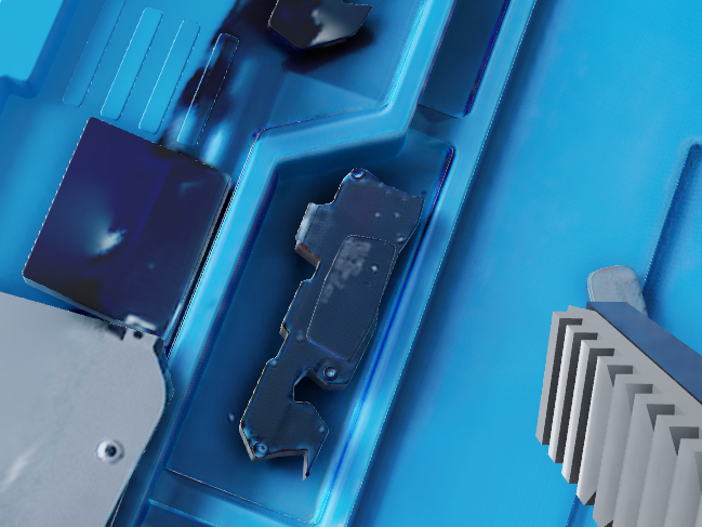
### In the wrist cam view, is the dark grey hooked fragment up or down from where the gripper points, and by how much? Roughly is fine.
For the arm to point straight at the dark grey hooked fragment, its up/down shift in the gripper's own frame is 3 cm up.

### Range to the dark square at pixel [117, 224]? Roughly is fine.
Along the camera's viewing axis, the dark square is 19 cm out.

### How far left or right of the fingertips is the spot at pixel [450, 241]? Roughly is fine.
To be in line with the spot at pixel [450, 241], the fingertips should slide 5 cm to the right.

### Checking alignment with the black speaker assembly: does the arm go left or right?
With the gripper as reference, the black speaker assembly sits to the right.

